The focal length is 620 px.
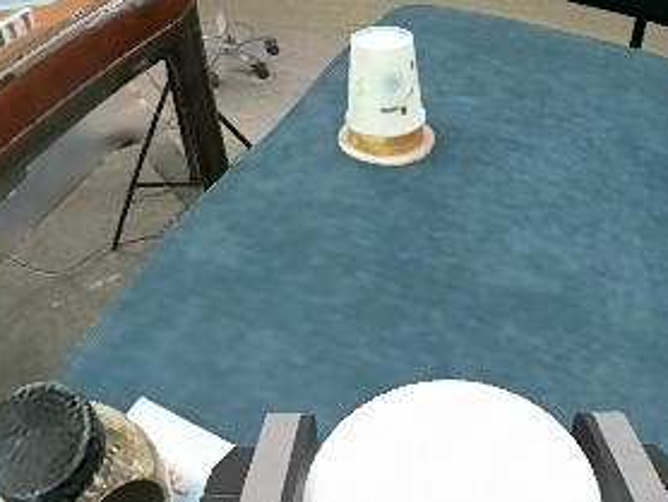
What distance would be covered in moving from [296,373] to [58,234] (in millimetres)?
1581

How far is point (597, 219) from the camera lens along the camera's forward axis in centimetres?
49.9

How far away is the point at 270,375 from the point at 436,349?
0.111 m

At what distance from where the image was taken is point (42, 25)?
0.989m

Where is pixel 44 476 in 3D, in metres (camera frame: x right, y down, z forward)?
(-0.130, 0.093, 0.242)

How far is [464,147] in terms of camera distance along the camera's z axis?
0.584 metres

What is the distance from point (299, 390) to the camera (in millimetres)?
389

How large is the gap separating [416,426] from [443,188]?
0.470 metres

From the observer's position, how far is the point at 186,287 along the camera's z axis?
0.466 m

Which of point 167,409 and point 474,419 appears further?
point 167,409

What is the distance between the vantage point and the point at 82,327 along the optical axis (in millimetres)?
1468

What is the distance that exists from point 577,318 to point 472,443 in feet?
1.231

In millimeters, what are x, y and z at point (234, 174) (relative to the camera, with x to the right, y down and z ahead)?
(-92, -72, 571)

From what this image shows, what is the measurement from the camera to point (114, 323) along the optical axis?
44.5 cm

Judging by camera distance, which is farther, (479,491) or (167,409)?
(167,409)

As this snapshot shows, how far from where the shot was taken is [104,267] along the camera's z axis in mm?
1624
